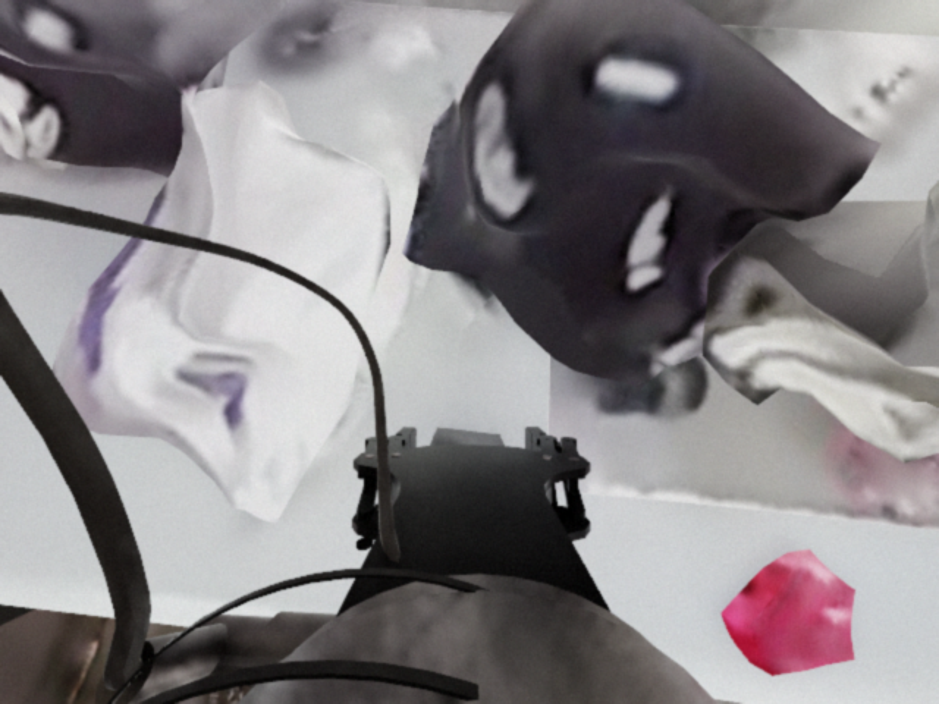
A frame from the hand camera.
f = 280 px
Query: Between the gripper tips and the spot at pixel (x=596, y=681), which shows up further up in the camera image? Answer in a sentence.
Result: In the camera image, the gripper tips appear further up.
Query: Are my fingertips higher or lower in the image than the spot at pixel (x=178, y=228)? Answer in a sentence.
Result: The fingertips are lower in the image.
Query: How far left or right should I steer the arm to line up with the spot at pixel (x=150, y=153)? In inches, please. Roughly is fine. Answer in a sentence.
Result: The left/right gap between the gripper fingers and the spot at pixel (x=150, y=153) measures 10 in to the left.
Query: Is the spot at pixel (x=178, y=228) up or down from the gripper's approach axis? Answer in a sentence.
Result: In the gripper's own frame, the vertical direction toward the spot at pixel (x=178, y=228) is up.
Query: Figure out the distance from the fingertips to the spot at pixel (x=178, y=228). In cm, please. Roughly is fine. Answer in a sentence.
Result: The spot at pixel (x=178, y=228) is located 26 cm from the end effector's fingertips.
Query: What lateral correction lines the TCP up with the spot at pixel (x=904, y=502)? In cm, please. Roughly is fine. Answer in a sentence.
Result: The arm's lateral step to align the jaws with the spot at pixel (x=904, y=502) is 29 cm to the right.
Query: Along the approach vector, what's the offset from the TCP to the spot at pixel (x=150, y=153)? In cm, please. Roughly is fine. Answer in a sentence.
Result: The forward distance from the fingertips along the gripper's pointing direction to the spot at pixel (x=150, y=153) is 4 cm.
